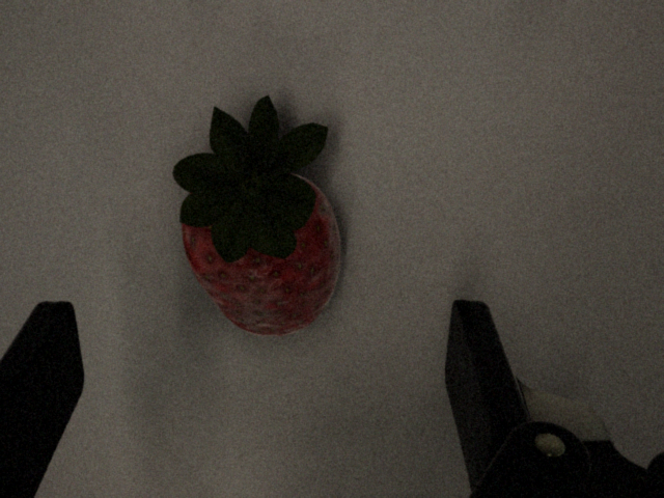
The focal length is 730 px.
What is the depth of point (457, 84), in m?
0.20
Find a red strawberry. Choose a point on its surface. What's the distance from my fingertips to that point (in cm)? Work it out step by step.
Where the fingertips would meet: pixel (267, 316), depth: about 16.1 cm
Red strawberry: pixel (265, 276), depth: about 19.3 cm
Ahead = object depth - fingertip depth = 19.3 - 16.1 = 3.2 cm
Right of the fingertips: about -0.3 cm
Down from the fingertips: about -0.8 cm
Straight-line distance = sqrt(ahead^2 + right^2 + down^2) = sqrt(3.2^2 + (-0.3)^2 + (-0.8)^2) = 3.3 cm
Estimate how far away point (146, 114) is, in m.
0.21
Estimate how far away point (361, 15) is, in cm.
19.4
